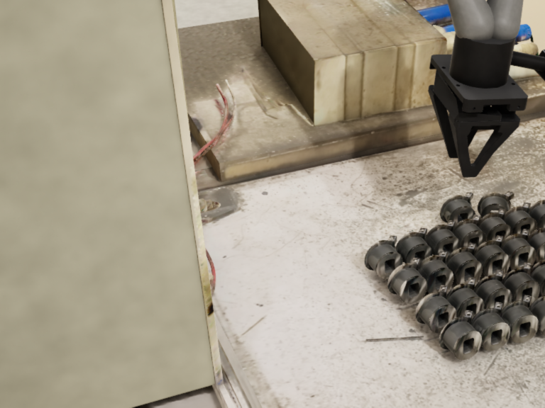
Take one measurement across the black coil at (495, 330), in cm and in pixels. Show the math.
True size ≈ 3.7 cm
Edge pixels: (484, 309), (503, 345)
Apparent size = √((503 - 484)² + (345 - 309)²) = 41 px
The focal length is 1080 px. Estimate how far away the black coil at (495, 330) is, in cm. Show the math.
Distance = focal length × true size / apparent size = 1080 × 3.7 / 41 = 97.5 cm
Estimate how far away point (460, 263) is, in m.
1.040
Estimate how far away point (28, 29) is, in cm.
69.9
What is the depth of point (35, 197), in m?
0.762
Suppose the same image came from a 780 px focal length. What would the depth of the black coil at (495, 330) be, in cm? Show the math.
Distance = focal length × true size / apparent size = 780 × 3.7 / 41 = 70.4 cm
